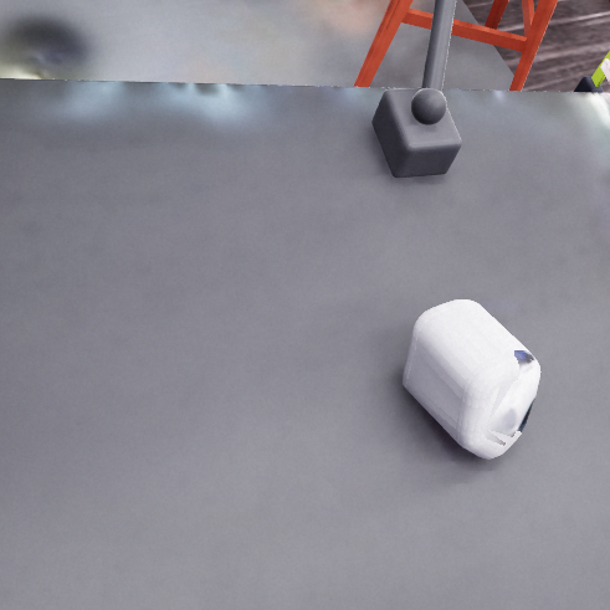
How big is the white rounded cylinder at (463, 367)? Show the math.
Physical size: about 9.9 cm
Endpoints: (416, 320), (524, 427)
Size in the image = sqrt((524 - 416)^2 + (427 - 320)^2) = 152 px
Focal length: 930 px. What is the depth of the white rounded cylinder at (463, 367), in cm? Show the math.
Depth = focal length * physical size / size in the image = 930 * 9.9 / 152 = 60.6 cm
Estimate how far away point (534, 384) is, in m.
0.584
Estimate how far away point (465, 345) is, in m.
0.578
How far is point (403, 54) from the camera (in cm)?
193.5
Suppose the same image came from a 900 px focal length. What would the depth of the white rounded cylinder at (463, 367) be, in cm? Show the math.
Depth = focal length * physical size / size in the image = 900 * 9.9 / 152 = 58.6 cm
